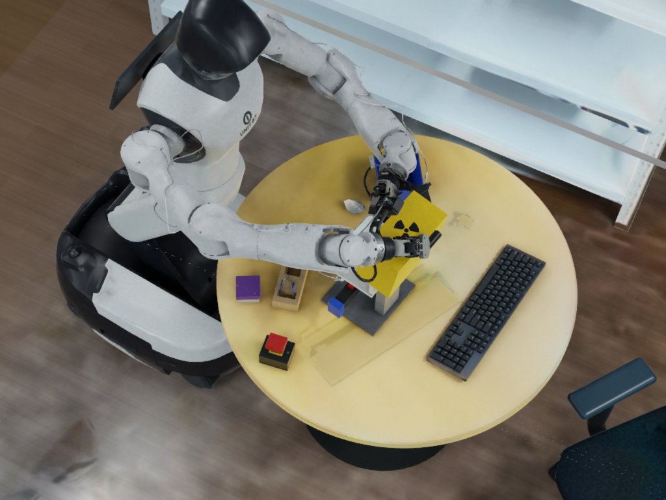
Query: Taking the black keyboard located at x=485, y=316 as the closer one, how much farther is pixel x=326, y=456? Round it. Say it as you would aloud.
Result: Sixty centimetres
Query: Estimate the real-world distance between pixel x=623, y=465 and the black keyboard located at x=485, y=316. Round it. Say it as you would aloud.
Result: Fifty-nine centimetres
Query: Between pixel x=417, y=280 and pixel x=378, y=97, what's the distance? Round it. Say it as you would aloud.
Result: One hundred twenty-five centimetres
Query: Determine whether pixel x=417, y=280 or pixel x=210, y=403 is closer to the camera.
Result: Pixel x=417, y=280
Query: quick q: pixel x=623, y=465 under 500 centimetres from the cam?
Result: Yes
